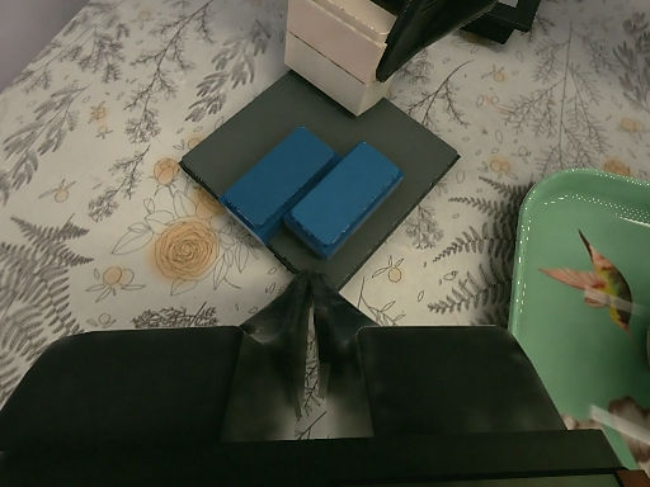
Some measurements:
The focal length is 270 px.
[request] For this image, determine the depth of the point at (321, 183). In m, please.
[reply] Roughly 0.143m.
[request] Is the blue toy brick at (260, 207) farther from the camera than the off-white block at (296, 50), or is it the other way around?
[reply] The off-white block.
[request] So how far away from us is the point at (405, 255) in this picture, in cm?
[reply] Roughly 16.9cm.
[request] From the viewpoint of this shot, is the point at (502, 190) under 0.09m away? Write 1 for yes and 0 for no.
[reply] 0
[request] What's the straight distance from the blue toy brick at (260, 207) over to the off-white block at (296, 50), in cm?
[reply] Roughly 10.8cm.
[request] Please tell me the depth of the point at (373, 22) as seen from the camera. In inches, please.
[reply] Roughly 5.6in.
